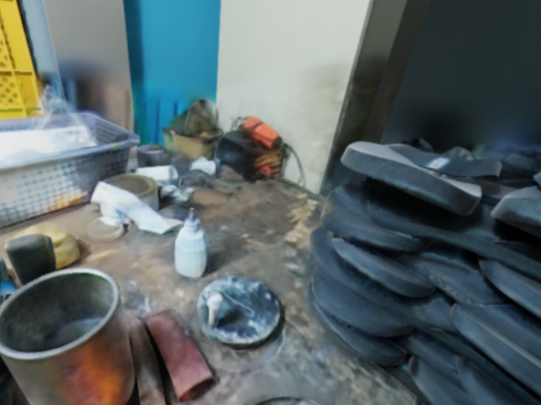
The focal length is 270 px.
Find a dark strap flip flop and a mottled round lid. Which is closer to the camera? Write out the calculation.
Dark strap flip flop: pixel (430, 181), depth ≈ 17.9 cm
Mottled round lid: pixel (224, 303), depth ≈ 32.5 cm
Compare the depths: 17.9 < 32.5
Closer to the camera: dark strap flip flop
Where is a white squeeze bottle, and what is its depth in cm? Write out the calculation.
Pixel: (195, 246)
Edges: (175, 249), (209, 249)
Size in the image = 209 - 175 = 34 px
Actual size ≈ 4.6 cm
Distance from the camera = focal length * actual size / size in the image = 270 * 4.6 / 34 = 36.5 cm
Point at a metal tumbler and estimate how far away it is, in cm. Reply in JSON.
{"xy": [47, 357], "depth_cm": 16.0}
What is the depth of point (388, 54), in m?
0.483
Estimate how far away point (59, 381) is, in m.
0.174
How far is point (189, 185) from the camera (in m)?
0.601
